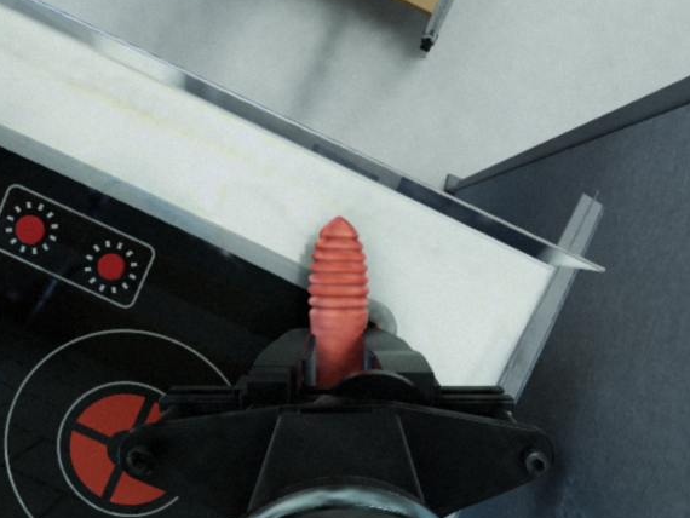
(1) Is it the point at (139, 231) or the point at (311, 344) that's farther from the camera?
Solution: It would be the point at (139, 231).
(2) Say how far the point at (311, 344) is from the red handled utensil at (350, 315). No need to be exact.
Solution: Approximately 2 cm.
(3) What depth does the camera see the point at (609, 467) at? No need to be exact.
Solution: Close to 22 cm.
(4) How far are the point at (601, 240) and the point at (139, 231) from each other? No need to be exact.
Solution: Approximately 29 cm.
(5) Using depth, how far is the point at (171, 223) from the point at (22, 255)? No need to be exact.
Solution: About 7 cm.
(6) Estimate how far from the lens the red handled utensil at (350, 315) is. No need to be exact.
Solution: The depth is 15 cm.
